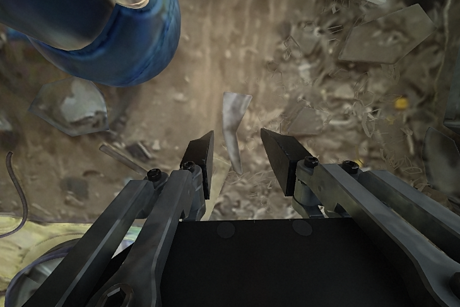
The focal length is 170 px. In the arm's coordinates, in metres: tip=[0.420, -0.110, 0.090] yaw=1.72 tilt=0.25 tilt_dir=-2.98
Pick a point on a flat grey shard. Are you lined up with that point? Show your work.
Flat grey shard: pixel (55, 105)
Where the gripper would land: (235, 130)
Offset right in the image: about -0.148 m
Offset up in the image: about 0.028 m
Image right, in the arm's axes = (cos(yaw), sin(yaw)) = (cos(1.72), sin(1.72)) = (-0.149, 0.989)
Image up, in the arm's axes = (-sin(yaw), cos(yaw)) = (-0.989, -0.149)
Move = offset right * image right + offset up * image up = -0.148 * (-0.149, 0.989) + 0.028 * (-0.989, -0.149) = (-0.006, -0.151) m
Target = tip + move = (0.420, -0.110) + (-0.006, -0.151) = (0.414, -0.261) m
Length of the move = sqrt((-0.006)^2 + (-0.151)^2) = 0.151 m
Lined up (within 0.02 m)? 0.151 >= 0.02, so no
